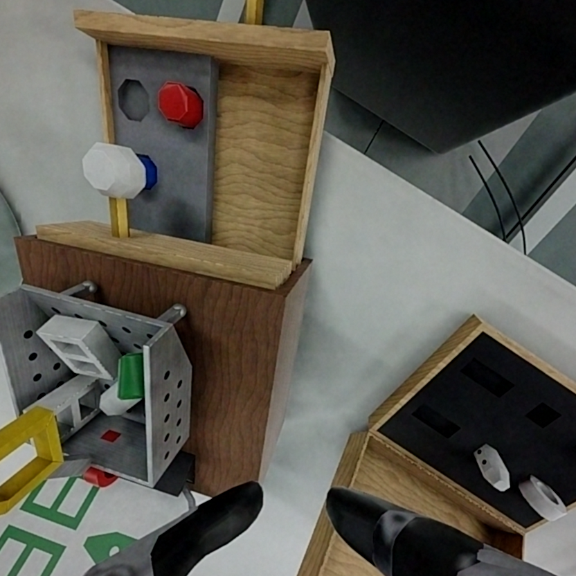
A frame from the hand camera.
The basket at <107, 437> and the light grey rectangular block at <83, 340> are 0.062 metres apart.
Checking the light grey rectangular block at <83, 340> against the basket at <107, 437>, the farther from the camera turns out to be the basket.
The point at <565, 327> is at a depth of 0.185 metres.
